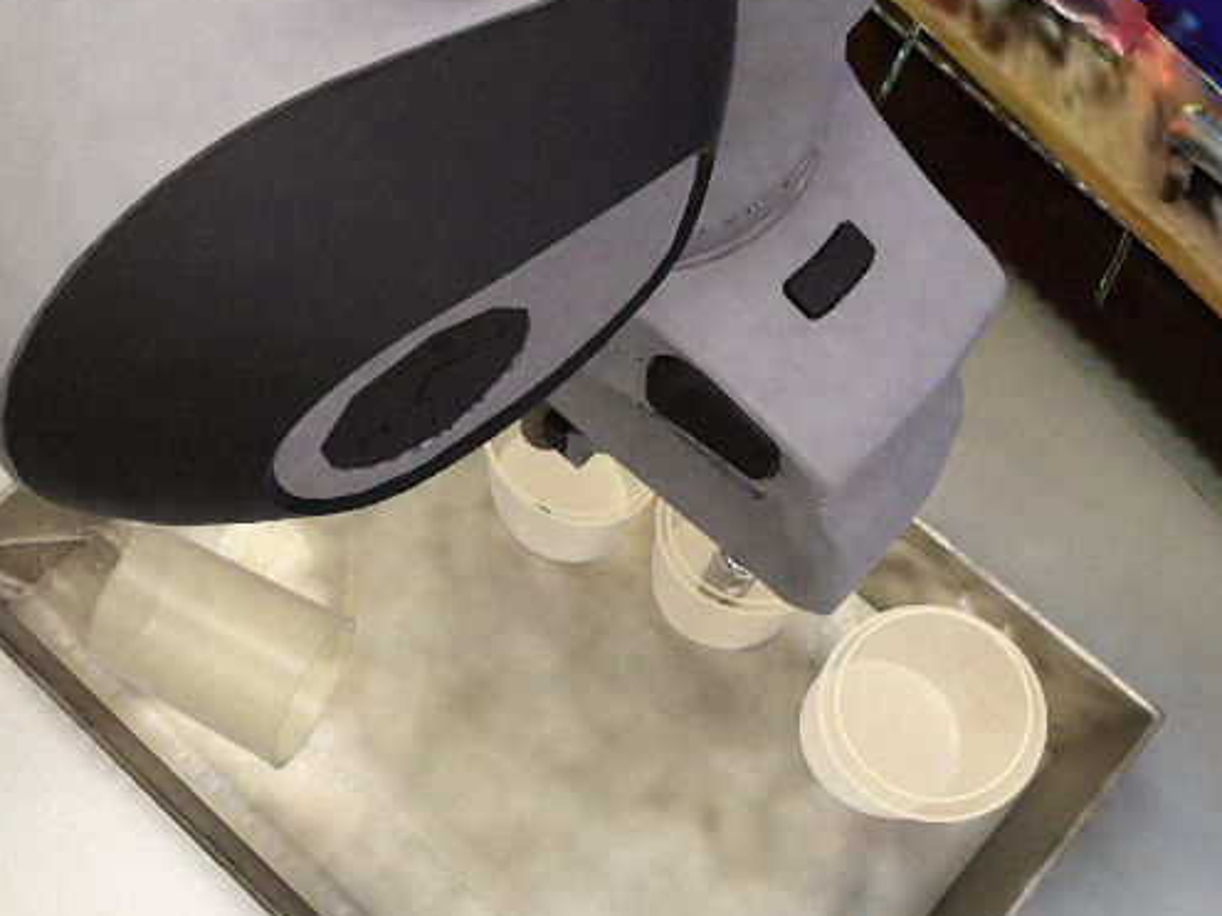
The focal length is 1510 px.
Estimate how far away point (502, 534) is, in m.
0.55
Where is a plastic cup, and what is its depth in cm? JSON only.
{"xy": [275, 638], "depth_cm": 47.6}
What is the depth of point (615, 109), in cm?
18.0
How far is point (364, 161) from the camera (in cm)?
16.3
